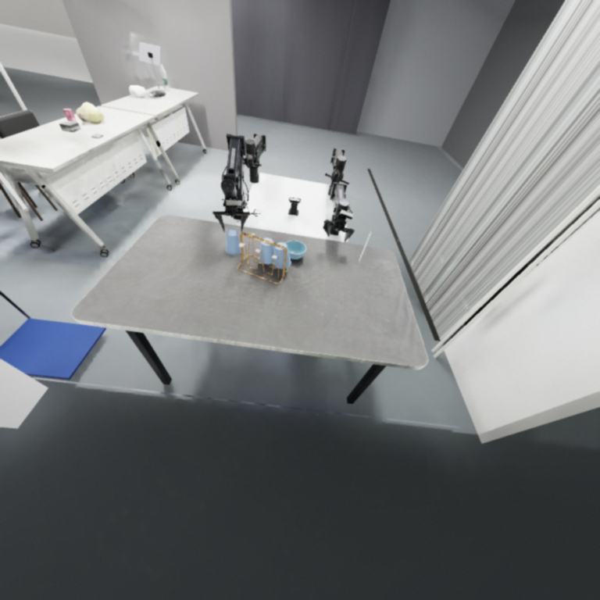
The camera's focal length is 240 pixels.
I'd like the distance from the camera to the spot at (367, 262). 1.38 metres
I'd like the distance from the camera to the gold wire cup rack at (252, 235). 1.10 metres
I'd like the distance from the camera to the spot at (386, 258). 1.43 metres
I'd like the distance from the camera to the spot at (212, 298). 1.05 metres
I'd like the distance from the camera to the spot at (381, 332). 1.06 metres
I'd like the distance from the camera to the spot at (186, 225). 1.38 metres
Has the spot at (342, 344) got more than 0.4 metres of space between it and the camera? Return a boolean. true
